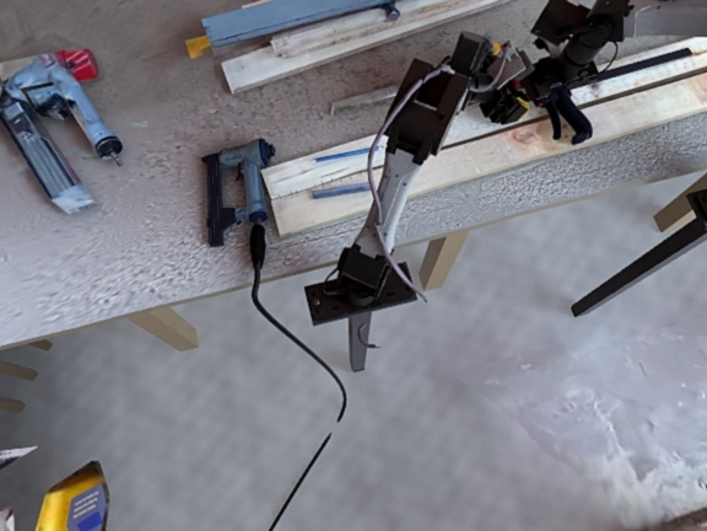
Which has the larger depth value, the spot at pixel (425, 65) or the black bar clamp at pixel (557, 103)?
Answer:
the black bar clamp at pixel (557, 103)
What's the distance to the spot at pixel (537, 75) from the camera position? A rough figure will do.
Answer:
45in
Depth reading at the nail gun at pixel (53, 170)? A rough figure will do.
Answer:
47in
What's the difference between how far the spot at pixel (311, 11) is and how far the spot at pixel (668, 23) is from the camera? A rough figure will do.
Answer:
14in
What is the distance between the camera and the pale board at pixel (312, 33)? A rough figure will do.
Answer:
50in
